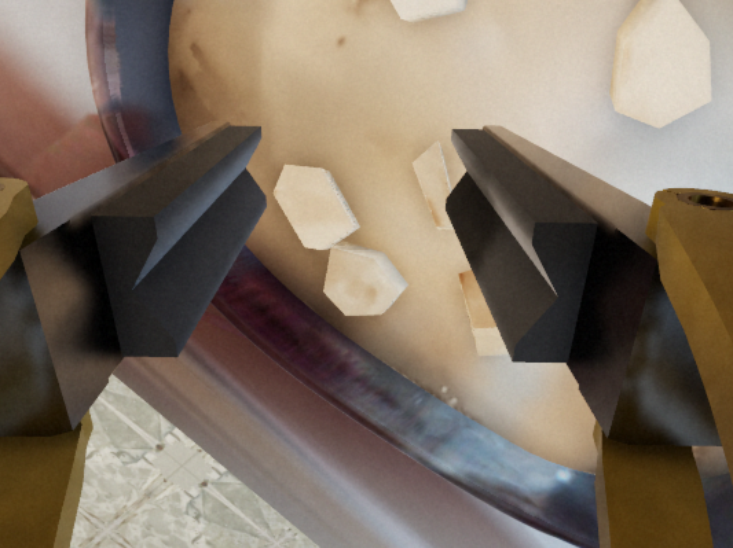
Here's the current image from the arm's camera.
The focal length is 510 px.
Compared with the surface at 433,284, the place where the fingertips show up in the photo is higher.
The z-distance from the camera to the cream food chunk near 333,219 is 217 mm.
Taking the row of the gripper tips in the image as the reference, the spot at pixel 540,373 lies below it.
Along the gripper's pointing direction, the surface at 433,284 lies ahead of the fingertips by 87 mm.
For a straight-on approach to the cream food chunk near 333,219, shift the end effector 12 mm to the left and 41 mm down.
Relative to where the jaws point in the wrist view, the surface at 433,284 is 76 mm down.
